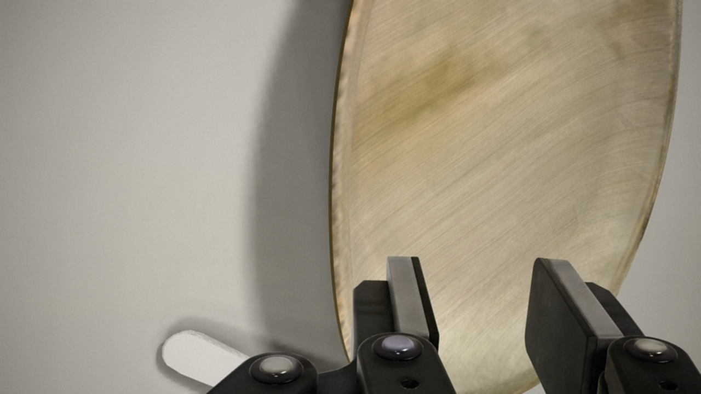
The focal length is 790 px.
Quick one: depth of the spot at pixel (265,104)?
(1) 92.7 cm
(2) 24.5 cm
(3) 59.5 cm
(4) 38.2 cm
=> 2
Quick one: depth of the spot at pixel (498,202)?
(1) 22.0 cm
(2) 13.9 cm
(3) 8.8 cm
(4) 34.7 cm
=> 4
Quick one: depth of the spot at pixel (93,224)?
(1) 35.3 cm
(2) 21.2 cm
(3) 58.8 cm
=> 2
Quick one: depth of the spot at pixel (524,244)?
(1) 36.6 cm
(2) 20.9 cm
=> 1
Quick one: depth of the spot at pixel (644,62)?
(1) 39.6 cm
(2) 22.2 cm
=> 1
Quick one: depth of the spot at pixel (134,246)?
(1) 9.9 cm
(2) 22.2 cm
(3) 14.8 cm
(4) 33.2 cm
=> 2
